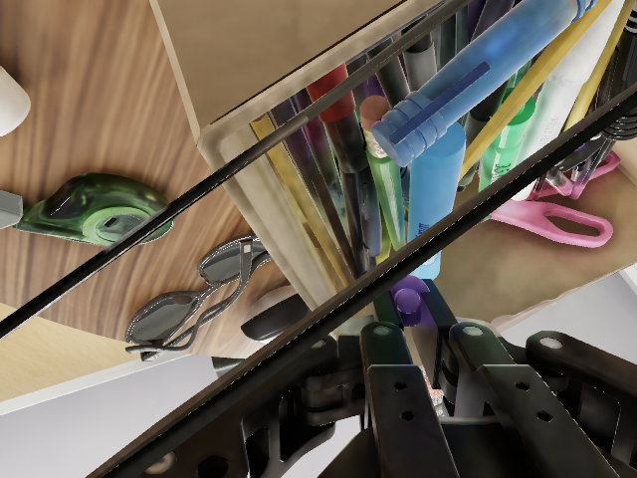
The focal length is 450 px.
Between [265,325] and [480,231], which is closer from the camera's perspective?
[480,231]

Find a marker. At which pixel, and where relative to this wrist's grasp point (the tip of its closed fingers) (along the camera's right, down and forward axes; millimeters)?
(437,107), offset (-1, -55, -62)

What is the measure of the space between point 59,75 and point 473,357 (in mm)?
165

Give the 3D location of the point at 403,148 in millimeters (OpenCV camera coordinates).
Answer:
(21, -22, 110)

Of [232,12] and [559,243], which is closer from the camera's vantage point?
[232,12]

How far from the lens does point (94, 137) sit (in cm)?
18.8

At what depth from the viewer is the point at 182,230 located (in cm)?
25.5

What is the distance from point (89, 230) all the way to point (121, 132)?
2.12 inches

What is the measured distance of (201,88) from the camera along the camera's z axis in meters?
0.08

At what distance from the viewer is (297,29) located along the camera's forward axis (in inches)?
2.99

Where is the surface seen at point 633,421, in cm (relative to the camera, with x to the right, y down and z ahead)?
(6.9, 4.0, 10.0)

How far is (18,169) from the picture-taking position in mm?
186

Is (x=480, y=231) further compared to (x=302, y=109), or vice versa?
(x=480, y=231)

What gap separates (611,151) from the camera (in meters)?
0.28

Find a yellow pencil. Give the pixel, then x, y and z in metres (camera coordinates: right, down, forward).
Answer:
(495, 124), at (0.073, -0.047, 0.187)

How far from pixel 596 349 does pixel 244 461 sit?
0.09 m

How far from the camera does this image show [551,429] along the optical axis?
8.1 centimetres

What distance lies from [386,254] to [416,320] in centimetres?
11.8

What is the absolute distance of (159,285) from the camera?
0.946 ft

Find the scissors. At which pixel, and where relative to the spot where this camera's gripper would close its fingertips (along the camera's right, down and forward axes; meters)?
(535, 211), offset (0.101, -0.040, 0.103)
